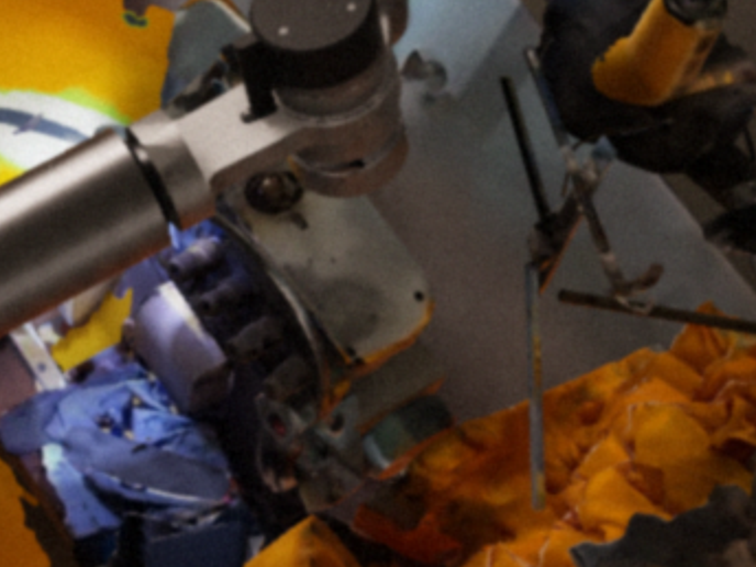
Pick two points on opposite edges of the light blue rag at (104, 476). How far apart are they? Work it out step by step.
Physical size ≈ 11.1 cm
Edges: (61, 513), (182, 412)
Size in pixels = √((182 − 61)² + (513 − 412)²) = 158 px
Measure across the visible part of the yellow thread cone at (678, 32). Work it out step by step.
Physical size ≈ 4.8 cm
Edges: (643, 14), (709, 48)
Size in pixels = √((709 − 643)² + (48 − 14)²) = 74 px
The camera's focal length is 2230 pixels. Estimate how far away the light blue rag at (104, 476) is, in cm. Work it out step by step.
Depth = focal length × physical size ÷ size in pixels = 2230 × 11.1 ÷ 158 = 156.7 cm
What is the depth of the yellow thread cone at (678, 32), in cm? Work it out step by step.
Depth = focal length × physical size ÷ size in pixels = 2230 × 4.8 ÷ 74 = 144.6 cm
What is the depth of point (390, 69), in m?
1.112
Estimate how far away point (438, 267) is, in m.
1.661
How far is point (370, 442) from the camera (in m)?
1.484
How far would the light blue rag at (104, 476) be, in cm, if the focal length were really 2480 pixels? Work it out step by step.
Depth = focal length × physical size ÷ size in pixels = 2480 × 11.1 ÷ 158 = 174.2 cm
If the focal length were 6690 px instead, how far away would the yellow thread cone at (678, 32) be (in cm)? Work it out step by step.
Depth = focal length × physical size ÷ size in pixels = 6690 × 4.8 ÷ 74 = 433.9 cm
